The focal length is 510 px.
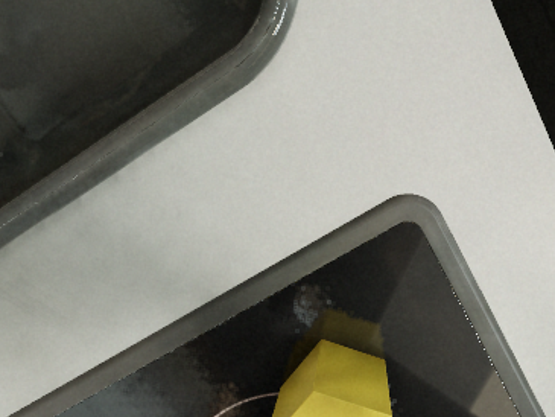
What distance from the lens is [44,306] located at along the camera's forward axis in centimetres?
19.8

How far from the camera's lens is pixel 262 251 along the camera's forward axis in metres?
0.182

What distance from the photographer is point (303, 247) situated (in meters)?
0.180

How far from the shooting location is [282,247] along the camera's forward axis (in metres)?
0.181

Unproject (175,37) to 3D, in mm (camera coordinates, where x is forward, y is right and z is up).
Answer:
(238, -37, 65)

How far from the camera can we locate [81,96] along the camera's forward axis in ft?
0.813

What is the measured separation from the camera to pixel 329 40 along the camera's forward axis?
170 millimetres

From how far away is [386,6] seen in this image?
0.166 m

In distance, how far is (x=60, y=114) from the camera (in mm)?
250

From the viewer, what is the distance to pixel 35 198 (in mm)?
185
